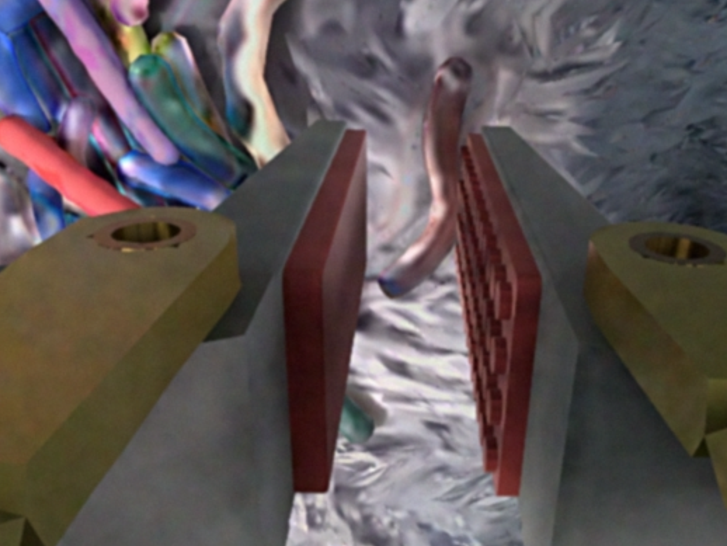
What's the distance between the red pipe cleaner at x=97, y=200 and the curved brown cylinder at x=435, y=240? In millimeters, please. 64 mm
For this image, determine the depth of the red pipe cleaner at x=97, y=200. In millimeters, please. 135 mm
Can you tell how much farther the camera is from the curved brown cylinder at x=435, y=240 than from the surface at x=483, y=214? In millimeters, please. 70 mm
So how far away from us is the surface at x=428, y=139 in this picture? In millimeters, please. 135 mm
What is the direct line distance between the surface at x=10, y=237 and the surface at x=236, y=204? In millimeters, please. 113 mm
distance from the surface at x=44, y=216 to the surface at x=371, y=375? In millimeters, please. 75 mm
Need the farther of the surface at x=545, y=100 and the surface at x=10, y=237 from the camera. the surface at x=10, y=237
